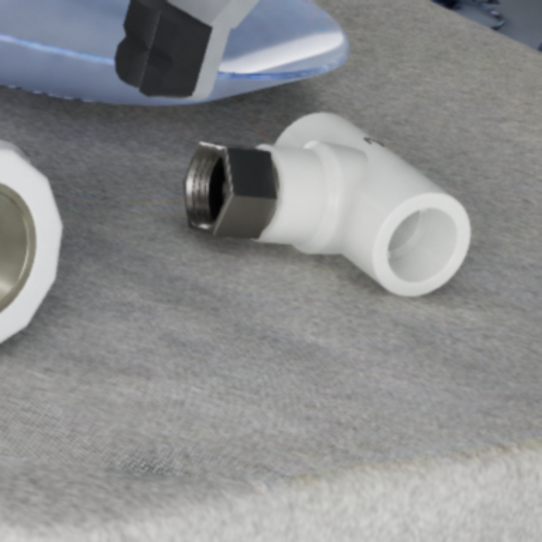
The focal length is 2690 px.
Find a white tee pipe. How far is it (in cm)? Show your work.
Pixel: (350, 201)
Edge pixels: (196, 150), (469, 237)
Span in the image = sqrt((469 - 196)**2 + (237 - 150)**2) = 287 px
True span ~ 7.4 cm
Distance = focal length * true span / span in the image = 2690 * 7.4 / 287 = 69.4 cm
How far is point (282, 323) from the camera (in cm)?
64.8
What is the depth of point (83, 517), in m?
0.514
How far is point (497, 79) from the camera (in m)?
0.959
